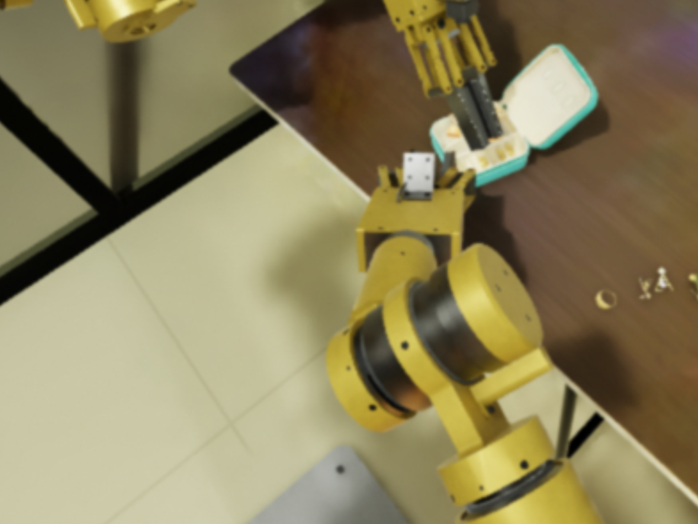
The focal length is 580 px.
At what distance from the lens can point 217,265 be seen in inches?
62.32

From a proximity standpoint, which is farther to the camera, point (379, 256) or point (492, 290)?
point (379, 256)

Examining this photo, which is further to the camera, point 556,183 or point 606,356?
point 556,183

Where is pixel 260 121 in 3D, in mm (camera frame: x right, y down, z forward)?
(-247, -406, 1714)

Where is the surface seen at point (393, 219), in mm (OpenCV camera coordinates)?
(38, -35, 476)

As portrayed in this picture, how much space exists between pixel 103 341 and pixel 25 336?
20.7 cm

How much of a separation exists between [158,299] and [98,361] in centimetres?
19.7

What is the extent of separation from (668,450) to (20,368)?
4.922ft

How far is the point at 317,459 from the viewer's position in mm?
1316

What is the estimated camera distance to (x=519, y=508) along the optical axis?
0.260 m

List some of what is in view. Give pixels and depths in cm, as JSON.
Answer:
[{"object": "teal jewelry case", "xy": [540, 93], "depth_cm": 66.3}]

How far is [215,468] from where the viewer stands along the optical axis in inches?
53.20

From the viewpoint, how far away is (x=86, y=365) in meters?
1.523

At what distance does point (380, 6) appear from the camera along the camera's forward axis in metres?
0.850

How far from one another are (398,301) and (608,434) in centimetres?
111.8

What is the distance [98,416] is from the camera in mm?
1458

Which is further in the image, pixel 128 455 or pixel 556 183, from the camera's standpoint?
pixel 128 455

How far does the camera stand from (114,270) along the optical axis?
163.2 cm
